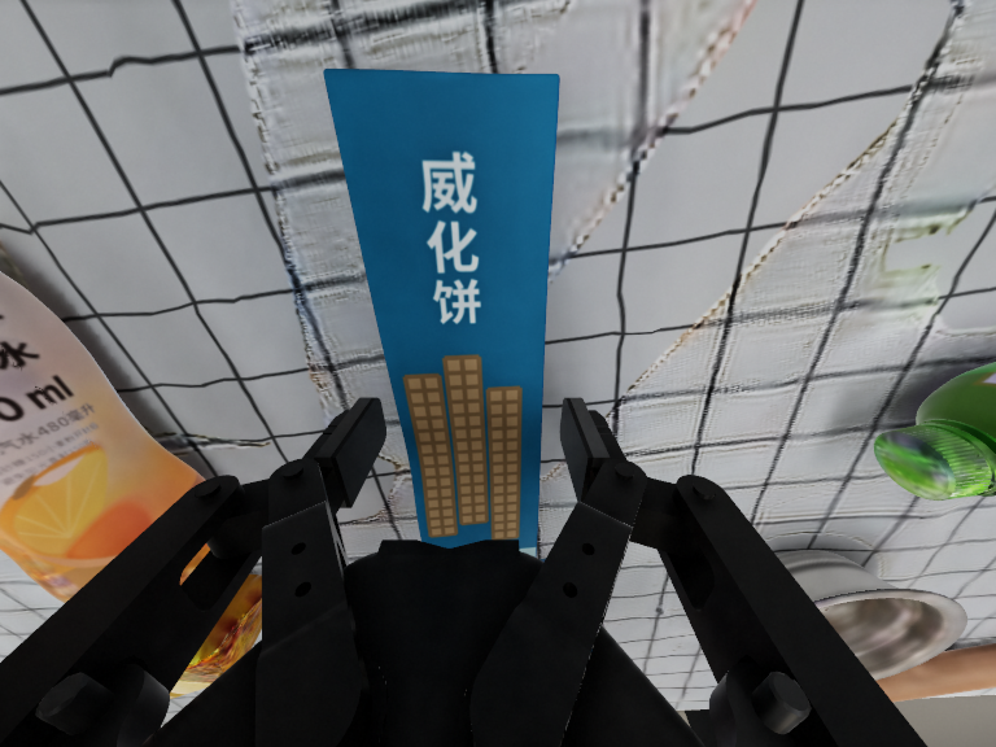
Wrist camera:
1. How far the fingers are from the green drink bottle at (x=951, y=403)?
0.218 metres
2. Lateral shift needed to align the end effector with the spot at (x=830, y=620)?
0.267 metres right
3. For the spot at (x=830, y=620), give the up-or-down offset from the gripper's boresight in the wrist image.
0.203 metres down
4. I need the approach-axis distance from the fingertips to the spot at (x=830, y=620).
0.014 metres
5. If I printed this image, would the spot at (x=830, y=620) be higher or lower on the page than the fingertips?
lower
